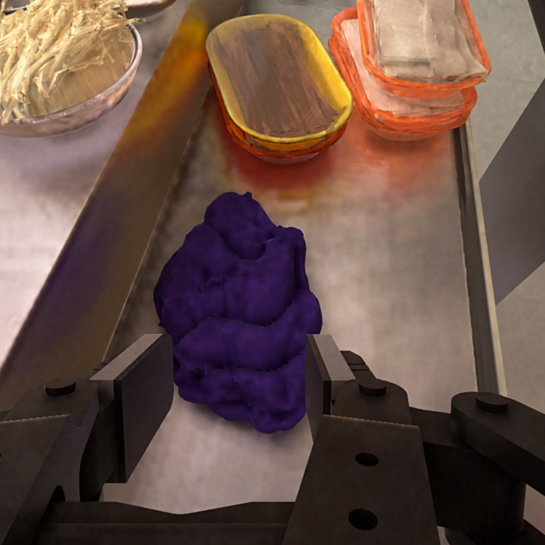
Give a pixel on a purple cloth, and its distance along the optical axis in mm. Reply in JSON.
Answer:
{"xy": [222, 277], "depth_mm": 292}

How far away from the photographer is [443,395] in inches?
11.52

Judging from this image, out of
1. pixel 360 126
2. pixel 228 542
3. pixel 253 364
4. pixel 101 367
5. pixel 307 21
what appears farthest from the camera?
pixel 307 21

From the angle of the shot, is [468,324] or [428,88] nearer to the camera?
[468,324]

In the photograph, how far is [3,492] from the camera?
0.123 feet

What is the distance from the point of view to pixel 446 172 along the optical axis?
40.6 cm

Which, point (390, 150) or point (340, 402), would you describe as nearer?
point (340, 402)

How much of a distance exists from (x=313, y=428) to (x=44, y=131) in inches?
9.86

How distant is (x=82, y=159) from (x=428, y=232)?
0.291 meters

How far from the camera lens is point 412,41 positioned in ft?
1.291

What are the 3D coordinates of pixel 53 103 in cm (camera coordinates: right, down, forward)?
(-13.0, -10.0, 23.8)

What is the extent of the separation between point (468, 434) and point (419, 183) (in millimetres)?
373

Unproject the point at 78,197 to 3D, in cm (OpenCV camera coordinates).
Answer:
(-12.4, -4.8, 25.6)

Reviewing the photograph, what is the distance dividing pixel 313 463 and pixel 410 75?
412 millimetres

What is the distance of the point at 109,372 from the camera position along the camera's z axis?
84 mm

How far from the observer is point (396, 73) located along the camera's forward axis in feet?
1.239

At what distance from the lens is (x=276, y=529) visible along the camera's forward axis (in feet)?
0.135

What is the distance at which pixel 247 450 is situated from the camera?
0.273 metres
